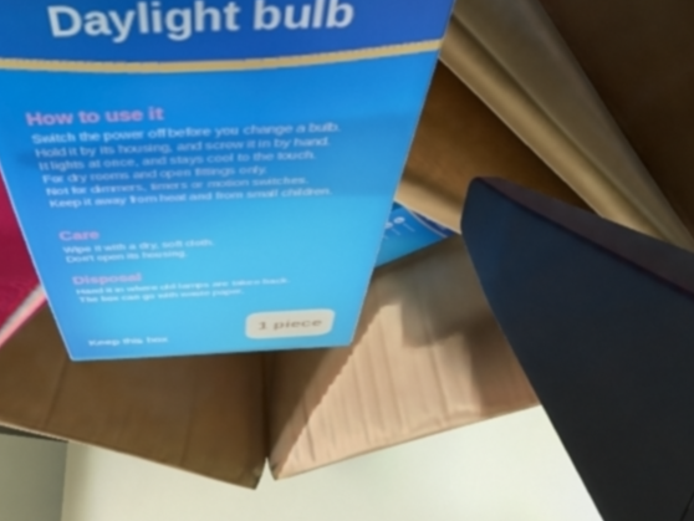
<question>How far off is point (x=662, y=340) from point (x=193, y=279)? Give it in cm.</question>
<answer>about 8.3 cm</answer>
<question>Which is the more faraway one, point (x=265, y=455) or point (x=569, y=315)?</question>
<answer>point (x=265, y=455)</answer>
<question>What distance is point (x=658, y=251) from the camera at? Give it in cm.</question>
<answer>about 9.3 cm</answer>
<question>Which is nearest the camera out of point (x=662, y=340) and point (x=530, y=437)?</question>
<answer>point (x=662, y=340)</answer>
<question>In three-dimensional space, how far apart are point (x=265, y=455) and point (x=569, y=315)? Give it in cm.</question>
<answer>about 57.8 cm</answer>
<question>what depth is point (x=366, y=483) at
Give it in cm.</question>
<answer>about 153.2 cm</answer>
